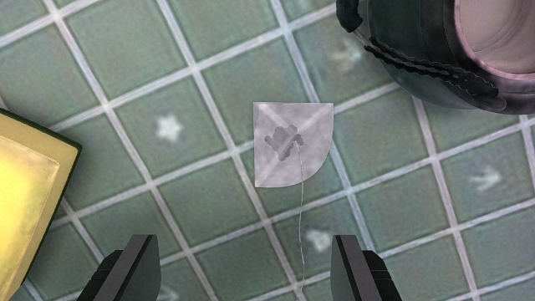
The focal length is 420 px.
In this wrist-cam shot, is the tea bag at pixel (274, 158) on the left or the right side of the fingers? -> right
hmm, the surface at (497, 29)... left of my hand or right? -> right
What's the along-axis gap between the gripper tips and the surface at (95, 245) (cm)? -> 9.3 cm
Estimate how much forward motion is left before the fingertips draw level with the tea bag at pixel (274, 158). Answer in cm. -> 8.0 cm
how much left or right till im lined up with the surface at (415, 181)
Answer in cm. -> right 8.9 cm
Should the end effector go left or right so it's aligned with the surface at (95, 245)? -> left
by how far is the tea bag at pixel (274, 158) above or below the gripper axis in the wrist cam image
Answer in cm. -> up 0.7 cm
